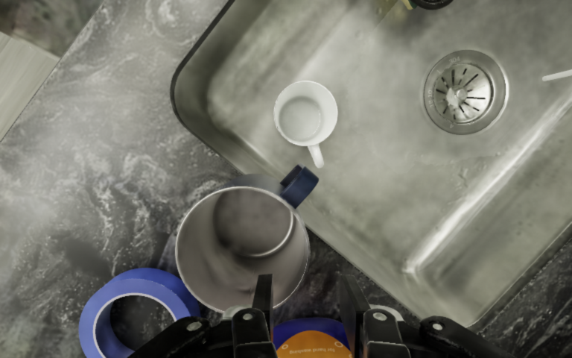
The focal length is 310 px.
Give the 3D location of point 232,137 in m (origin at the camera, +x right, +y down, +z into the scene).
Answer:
(-0.074, -0.056, 0.423)

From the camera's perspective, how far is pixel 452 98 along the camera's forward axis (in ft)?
1.506

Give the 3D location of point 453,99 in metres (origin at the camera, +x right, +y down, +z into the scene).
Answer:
(0.248, -0.118, 0.459)

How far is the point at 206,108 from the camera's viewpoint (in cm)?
40.1

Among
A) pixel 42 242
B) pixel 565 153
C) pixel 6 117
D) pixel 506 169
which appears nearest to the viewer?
pixel 42 242

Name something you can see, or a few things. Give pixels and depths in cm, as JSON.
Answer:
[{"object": "white cup", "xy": [312, 104], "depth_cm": 42.3}, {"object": "dark blue cup", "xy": [222, 240], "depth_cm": 29.4}]

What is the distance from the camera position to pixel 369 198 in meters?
0.452

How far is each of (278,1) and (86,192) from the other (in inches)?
12.62

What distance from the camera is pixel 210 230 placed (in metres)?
0.279

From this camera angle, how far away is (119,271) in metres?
0.306

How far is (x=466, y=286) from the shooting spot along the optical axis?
1.212 feet

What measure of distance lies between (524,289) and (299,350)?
23.8 centimetres

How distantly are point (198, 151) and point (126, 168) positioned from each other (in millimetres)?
71

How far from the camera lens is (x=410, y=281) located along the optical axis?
42.0 cm

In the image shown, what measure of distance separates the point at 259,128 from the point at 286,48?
115mm

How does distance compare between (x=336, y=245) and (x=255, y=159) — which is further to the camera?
(x=255, y=159)

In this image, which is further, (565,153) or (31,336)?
(565,153)

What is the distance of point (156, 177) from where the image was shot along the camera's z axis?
0.969 feet
